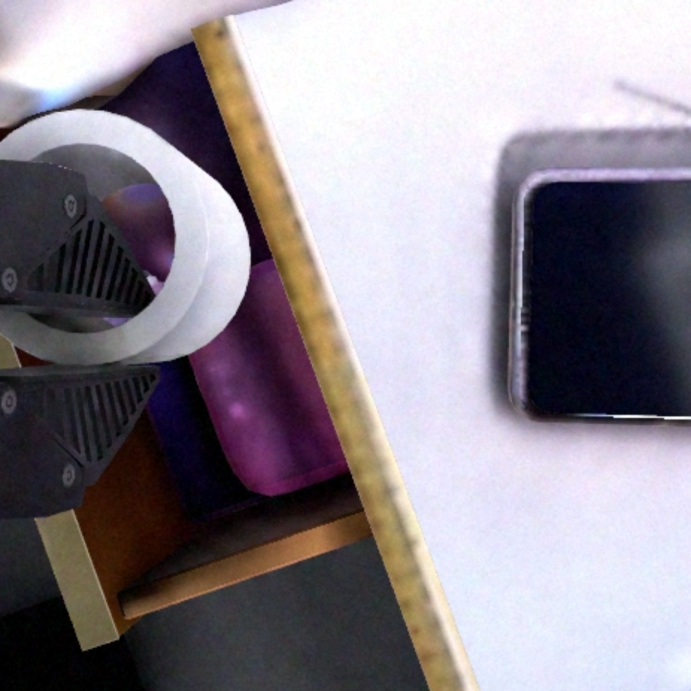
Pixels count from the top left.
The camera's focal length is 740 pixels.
- What's the depth to the white tape roll at (184, 299)?
- 188 mm
- Find the depth of the smartphone at (615, 294).
- 213 mm
- does the surface at (15, 578) sit further than 320 mm away from the lens
(yes/no)
- yes
